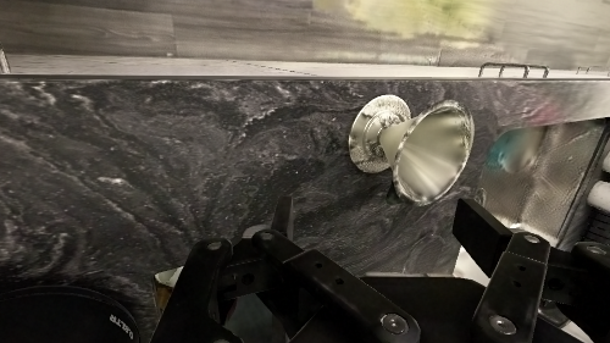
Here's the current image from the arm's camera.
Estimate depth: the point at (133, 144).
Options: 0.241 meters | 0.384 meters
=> 0.241 meters
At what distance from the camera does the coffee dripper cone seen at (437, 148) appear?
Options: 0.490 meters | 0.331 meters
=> 0.331 meters
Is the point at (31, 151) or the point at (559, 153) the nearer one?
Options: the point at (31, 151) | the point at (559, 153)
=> the point at (31, 151)
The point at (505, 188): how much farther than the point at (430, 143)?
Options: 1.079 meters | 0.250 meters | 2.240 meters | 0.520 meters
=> 0.520 meters
